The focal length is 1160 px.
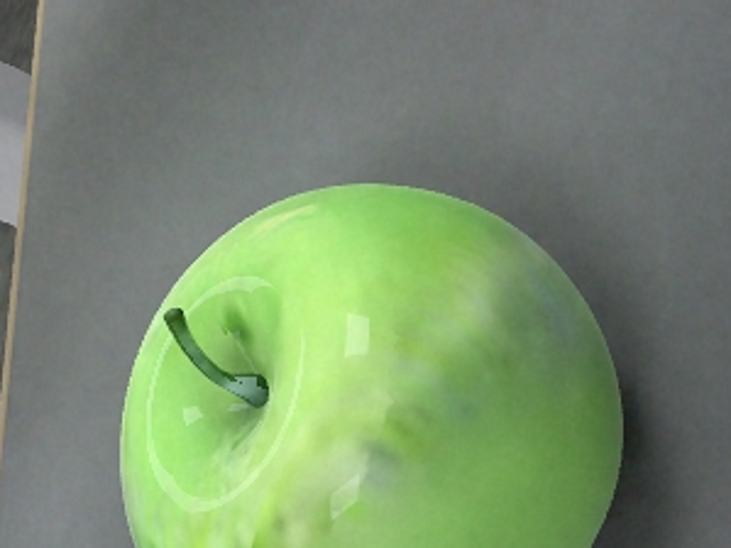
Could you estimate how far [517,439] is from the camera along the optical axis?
16.1cm

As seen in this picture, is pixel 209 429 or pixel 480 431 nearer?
pixel 480 431

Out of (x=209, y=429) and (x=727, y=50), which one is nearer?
(x=209, y=429)

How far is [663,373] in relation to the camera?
0.670ft

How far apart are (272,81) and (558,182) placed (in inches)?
4.13

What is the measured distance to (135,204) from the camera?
340mm

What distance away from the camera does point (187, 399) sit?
0.597 ft

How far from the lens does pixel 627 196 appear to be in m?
0.22

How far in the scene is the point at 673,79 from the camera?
0.725ft

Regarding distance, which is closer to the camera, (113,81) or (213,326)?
(213,326)

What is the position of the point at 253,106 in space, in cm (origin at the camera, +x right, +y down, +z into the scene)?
(-3.1, -4.5, 31.3)

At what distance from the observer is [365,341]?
0.16m

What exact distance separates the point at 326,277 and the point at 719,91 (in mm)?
88

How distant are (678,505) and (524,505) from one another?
1.73 inches

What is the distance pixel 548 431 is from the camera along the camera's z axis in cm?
16.4

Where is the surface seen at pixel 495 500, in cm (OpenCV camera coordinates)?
(1.7, 3.0, 15.9)

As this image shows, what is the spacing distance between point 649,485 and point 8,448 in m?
0.21

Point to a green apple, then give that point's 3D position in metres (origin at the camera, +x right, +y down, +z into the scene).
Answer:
(282,458), at (-0.011, 0.025, 0.159)
